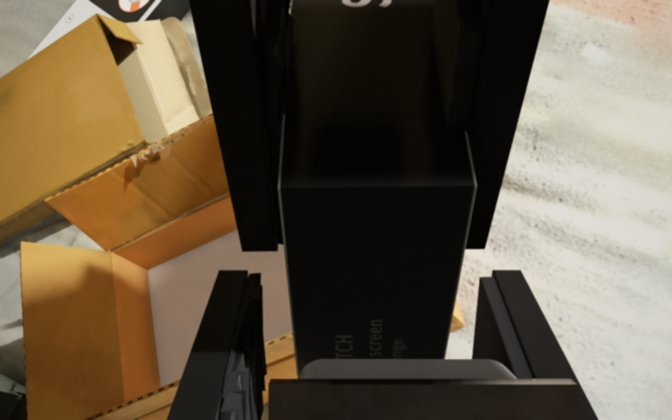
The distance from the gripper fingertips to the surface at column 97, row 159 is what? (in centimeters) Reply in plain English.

I estimate 41.7 centimetres.

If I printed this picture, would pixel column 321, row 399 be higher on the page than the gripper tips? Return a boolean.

False.

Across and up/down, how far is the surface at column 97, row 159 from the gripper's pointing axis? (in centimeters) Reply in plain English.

The alignment correction needed for the surface at column 97, row 159 in the gripper frame is 18.2 centimetres to the left and 9.8 centimetres down.

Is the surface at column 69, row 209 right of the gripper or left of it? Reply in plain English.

For the surface at column 69, row 209, it's left.

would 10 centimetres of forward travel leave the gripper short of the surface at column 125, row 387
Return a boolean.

true

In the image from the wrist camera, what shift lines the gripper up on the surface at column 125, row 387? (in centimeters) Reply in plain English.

It needs 13.6 centimetres to the left and 19.0 centimetres down.

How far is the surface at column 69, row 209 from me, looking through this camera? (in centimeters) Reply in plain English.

The surface at column 69, row 209 sits about 45.9 centimetres away.

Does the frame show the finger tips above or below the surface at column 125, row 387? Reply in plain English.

The finger tips appear above the surface at column 125, row 387 in the frame.

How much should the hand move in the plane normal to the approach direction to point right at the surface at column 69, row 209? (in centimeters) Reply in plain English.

The in-plane displacement from the gripper axis to the surface at column 69, row 209 amounts to 17.3 centimetres to the left and 9.7 centimetres down.

